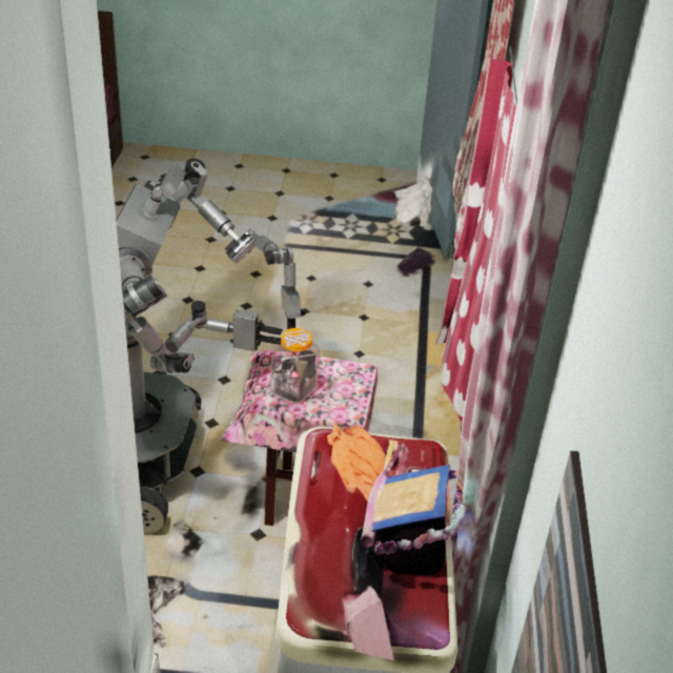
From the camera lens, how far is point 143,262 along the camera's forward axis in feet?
10.90

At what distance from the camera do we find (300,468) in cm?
297.2

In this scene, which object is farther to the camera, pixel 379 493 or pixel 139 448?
pixel 139 448

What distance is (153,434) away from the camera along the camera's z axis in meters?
3.91

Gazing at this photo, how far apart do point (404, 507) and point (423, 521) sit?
9.3cm

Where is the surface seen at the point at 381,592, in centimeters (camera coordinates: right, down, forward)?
(11.7, 66.8, 261.8)

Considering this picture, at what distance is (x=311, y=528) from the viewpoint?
278.9cm

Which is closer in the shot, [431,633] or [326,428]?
[431,633]

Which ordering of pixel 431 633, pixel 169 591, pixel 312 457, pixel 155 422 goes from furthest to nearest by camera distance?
pixel 155 422 > pixel 169 591 > pixel 312 457 > pixel 431 633

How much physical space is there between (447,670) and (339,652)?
27.5 cm

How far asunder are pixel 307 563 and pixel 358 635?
0.27 m

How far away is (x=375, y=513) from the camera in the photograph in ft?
8.93

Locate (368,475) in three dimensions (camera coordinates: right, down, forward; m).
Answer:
(0.095, 0.412, 2.966)

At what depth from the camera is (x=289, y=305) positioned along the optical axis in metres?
3.56

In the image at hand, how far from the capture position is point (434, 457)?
3036 mm

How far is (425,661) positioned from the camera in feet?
8.13

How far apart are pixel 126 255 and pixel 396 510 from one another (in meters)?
1.27
